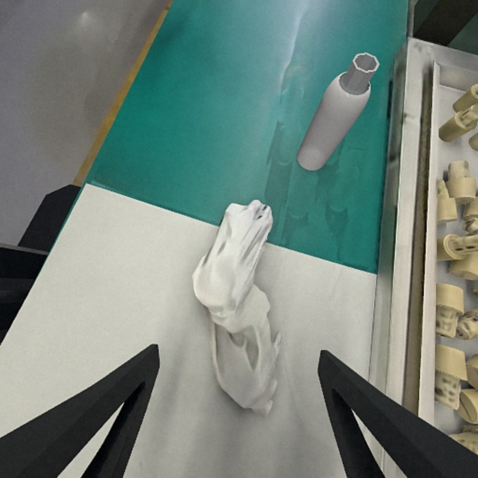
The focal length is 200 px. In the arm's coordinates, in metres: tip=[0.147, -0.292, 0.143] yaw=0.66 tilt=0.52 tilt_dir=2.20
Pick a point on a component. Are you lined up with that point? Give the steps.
Component: at (447, 303)
Spot straight below the gripper: (237, 335)
Gap right in the picture ~ 0.162 m
Gap up in the picture ~ 0.028 m
Picture right, in the arm's axes = (cos(yaw), sin(yaw)) = (cos(0.66), sin(0.66)) = (0.790, 0.613)
Picture up, in the arm's axes = (-sin(yaw), cos(yaw)) = (-0.613, 0.790)
Move = gap right * picture right + gap up * picture up = 0.162 * (0.790, 0.613) + 0.028 * (-0.613, 0.790) = (0.111, 0.121) m
Goal = tip + move = (0.147, -0.292) + (0.111, 0.121) = (0.258, -0.171) m
Length of the move = sqrt(0.111**2 + 0.121**2) = 0.164 m
Lined up (within 0.02 m)? 0.164 >= 0.02, so no
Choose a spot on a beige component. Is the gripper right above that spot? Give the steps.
Beige component: at (442, 212)
Spot straight below the gripper: (237, 335)
Gap right in the picture ~ 0.177 m
Gap up in the picture ~ 0.104 m
Picture right, in the arm's axes = (cos(yaw), sin(yaw)) = (cos(0.66), sin(0.66)) = (0.790, 0.613)
Picture up, in the arm's axes = (-sin(yaw), cos(yaw)) = (-0.613, 0.790)
Move = gap right * picture right + gap up * picture up = 0.177 * (0.790, 0.613) + 0.104 * (-0.613, 0.790) = (0.076, 0.191) m
Goal = tip + move = (0.147, -0.292) + (0.076, 0.191) = (0.223, -0.101) m
Length of the move = sqrt(0.076**2 + 0.191**2) = 0.206 m
Lined up (within 0.02 m)? 0.206 >= 0.02, so no
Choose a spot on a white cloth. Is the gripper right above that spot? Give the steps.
White cloth: at (256, 374)
Spot straight below the gripper: (237, 335)
Gap right in the picture ~ 0.014 m
Gap up in the picture ~ -0.026 m
Picture right, in the arm's axes = (cos(yaw), sin(yaw)) = (cos(0.66), sin(0.66)) = (0.790, 0.613)
Picture up, in the arm's axes = (-sin(yaw), cos(yaw)) = (-0.613, 0.790)
Move = gap right * picture right + gap up * picture up = 0.014 * (0.790, 0.613) + (-0.026) * (-0.613, 0.790) = (0.027, -0.012) m
Goal = tip + move = (0.147, -0.292) + (0.027, -0.012) = (0.174, -0.304) m
Length of the move = sqrt(0.027**2 + (-0.012)**2) = 0.030 m
Lined up (within 0.02 m)? 0.030 >= 0.02, so no
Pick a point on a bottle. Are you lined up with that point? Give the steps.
Bottle: at (337, 122)
Spot straight below the gripper: (237, 335)
Gap right in the picture ~ 0.066 m
Gap up in the picture ~ 0.152 m
Picture right, in the arm's axes = (cos(yaw), sin(yaw)) = (cos(0.66), sin(0.66)) = (0.790, 0.613)
Picture up, in the arm's axes = (-sin(yaw), cos(yaw)) = (-0.613, 0.790)
Move = gap right * picture right + gap up * picture up = 0.066 * (0.790, 0.613) + 0.152 * (-0.613, 0.790) = (-0.041, 0.161) m
Goal = tip + move = (0.147, -0.292) + (-0.041, 0.161) = (0.106, -0.131) m
Length of the move = sqrt((-0.041)**2 + 0.161**2) = 0.166 m
Lined up (within 0.02 m)? 0.166 >= 0.02, so no
